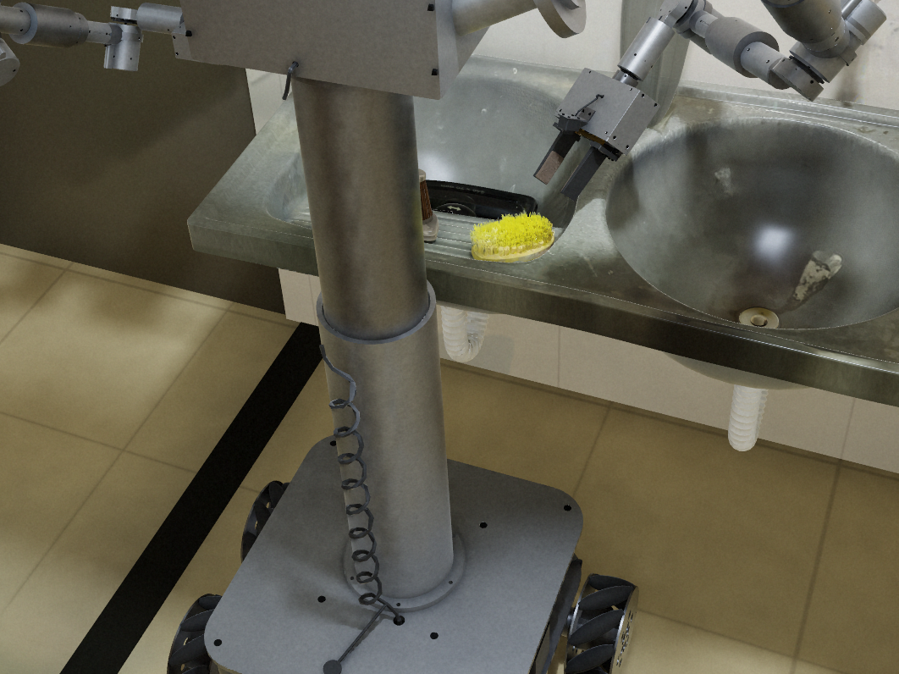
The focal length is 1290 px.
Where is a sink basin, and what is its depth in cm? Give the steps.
Location: (782, 190)
Edge pixels: (750, 115), (750, 307)
Size in pixels = 307 - 115 = 192 px
Physical size: about 29.8 cm
Depth = focal length * physical size / size in pixels = 1290 * 29.8 / 192 = 200.2 cm
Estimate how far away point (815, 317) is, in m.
1.948
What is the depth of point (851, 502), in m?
2.412
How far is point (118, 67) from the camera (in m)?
2.046
